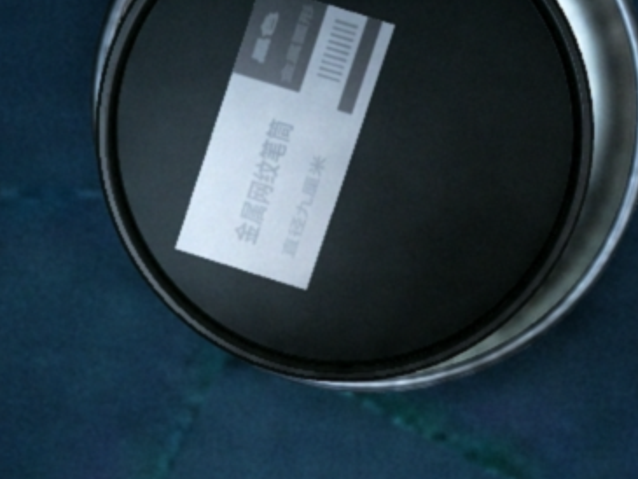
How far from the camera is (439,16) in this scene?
6.81 inches

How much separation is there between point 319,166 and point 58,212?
123mm

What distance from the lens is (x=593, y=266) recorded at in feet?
0.848

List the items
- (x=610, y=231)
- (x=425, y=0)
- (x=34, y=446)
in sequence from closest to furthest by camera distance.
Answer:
(x=425, y=0) → (x=610, y=231) → (x=34, y=446)

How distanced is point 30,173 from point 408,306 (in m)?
0.138

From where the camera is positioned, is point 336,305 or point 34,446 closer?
point 336,305

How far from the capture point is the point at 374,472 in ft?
0.924

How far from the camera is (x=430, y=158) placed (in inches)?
6.91

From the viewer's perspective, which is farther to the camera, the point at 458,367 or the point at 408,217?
the point at 458,367

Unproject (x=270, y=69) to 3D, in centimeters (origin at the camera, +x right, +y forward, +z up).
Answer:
(-0.8, 17.5, 2.8)

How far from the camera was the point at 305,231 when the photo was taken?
178 millimetres

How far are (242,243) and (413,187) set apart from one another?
30 millimetres

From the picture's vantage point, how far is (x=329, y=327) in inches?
7.07

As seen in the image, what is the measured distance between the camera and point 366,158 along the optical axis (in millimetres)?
176

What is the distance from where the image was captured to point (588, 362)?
275 mm

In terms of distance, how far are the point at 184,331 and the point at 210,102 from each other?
0.116 meters

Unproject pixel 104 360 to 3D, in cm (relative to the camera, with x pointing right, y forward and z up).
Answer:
(-5.7, 28.3, -3.2)

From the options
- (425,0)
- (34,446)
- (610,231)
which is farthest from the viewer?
(34,446)

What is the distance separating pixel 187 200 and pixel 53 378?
0.407ft

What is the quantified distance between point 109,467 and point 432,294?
0.142 metres

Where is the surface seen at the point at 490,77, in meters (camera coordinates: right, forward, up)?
(0.028, 0.173, 0.027)

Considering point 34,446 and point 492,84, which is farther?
point 34,446

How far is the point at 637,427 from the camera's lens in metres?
0.276
